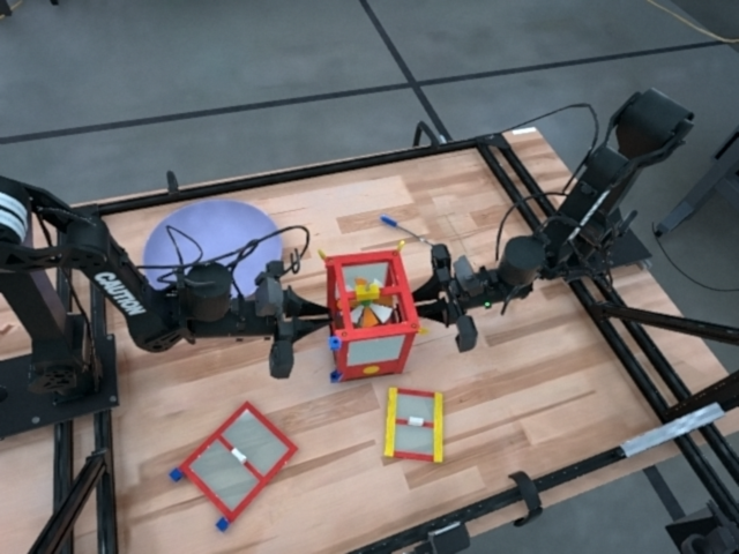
Prompt: please estimate depth for the pane at x=404, y=435
Response: 29.5 in

Prompt: Give me the range from the camera to the door at x=229, y=470.
Response: 27.5 in

Prompt: Need to know the nearer one: pixel x=58, y=345 or pixel x=446, y=320.
Response: pixel x=58, y=345

Prompt: Could you check if pixel x=97, y=541 is closer to the camera than 10 in? (yes/no)
Response: no

Prompt: Where along the depth axis is pixel x=387, y=394, counting from the camera?
Response: 31.1 in

